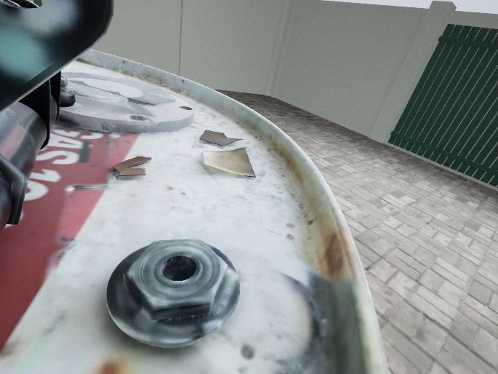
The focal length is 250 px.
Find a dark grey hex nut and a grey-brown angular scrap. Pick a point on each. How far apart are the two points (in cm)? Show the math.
Dark grey hex nut: pixel (155, 297), depth ~ 6.0 cm
Grey-brown angular scrap: pixel (214, 139), depth ~ 19.0 cm
Offset across the image ~ 7.6 cm
Depth offset = 19.0 - 6.0 = 13.0 cm
Total distance = sqrt(offset across the image**2 + depth offset**2) = sqrt(7.6**2 + 13.0**2) = 15.1 cm
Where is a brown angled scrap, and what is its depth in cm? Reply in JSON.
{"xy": [126, 168], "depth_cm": 12.6}
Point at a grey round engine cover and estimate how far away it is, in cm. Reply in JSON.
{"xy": [99, 102], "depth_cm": 18.0}
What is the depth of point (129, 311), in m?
0.06
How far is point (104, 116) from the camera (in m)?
0.16
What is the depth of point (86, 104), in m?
0.17
